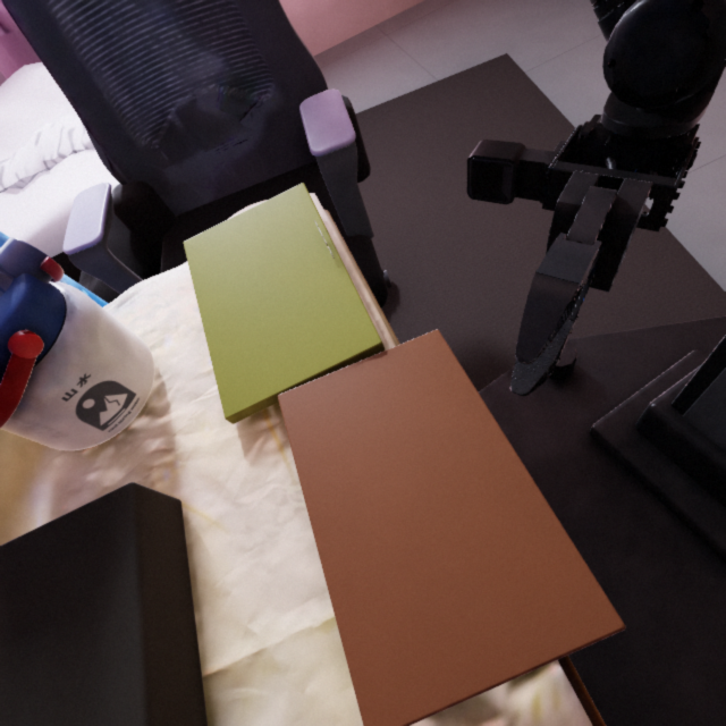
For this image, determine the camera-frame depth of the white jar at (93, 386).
about 311 millimeters
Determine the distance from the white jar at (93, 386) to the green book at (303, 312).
about 160 millimeters
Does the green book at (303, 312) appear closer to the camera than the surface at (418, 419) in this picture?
no
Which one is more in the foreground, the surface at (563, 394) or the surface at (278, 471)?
the surface at (278, 471)
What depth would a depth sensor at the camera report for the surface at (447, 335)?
about 1193 millimeters
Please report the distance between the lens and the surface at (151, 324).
about 413 millimeters
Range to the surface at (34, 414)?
about 293 millimeters
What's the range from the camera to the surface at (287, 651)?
about 246 millimeters
